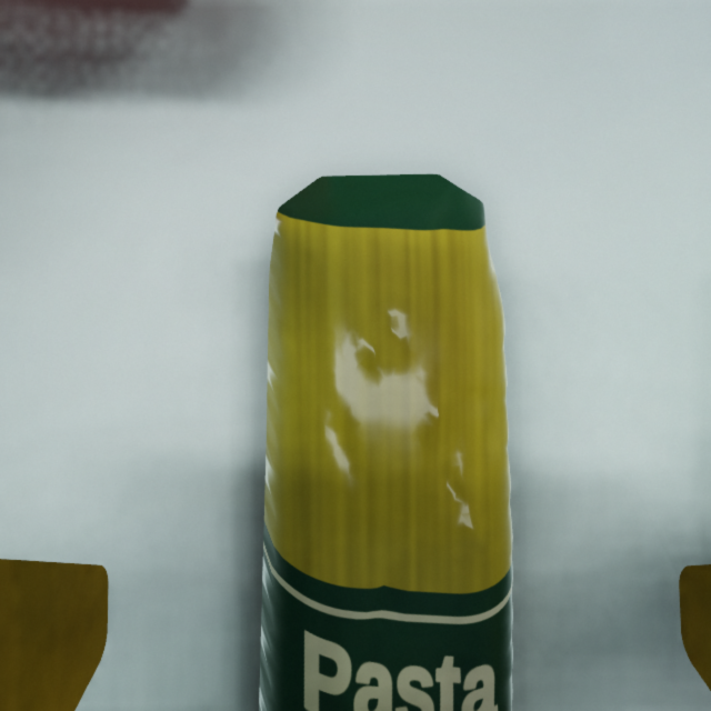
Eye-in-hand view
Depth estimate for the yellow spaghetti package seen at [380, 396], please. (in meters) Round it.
0.15
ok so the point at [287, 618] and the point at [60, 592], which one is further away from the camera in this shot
point at [287, 618]
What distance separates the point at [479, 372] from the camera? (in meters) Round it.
0.16
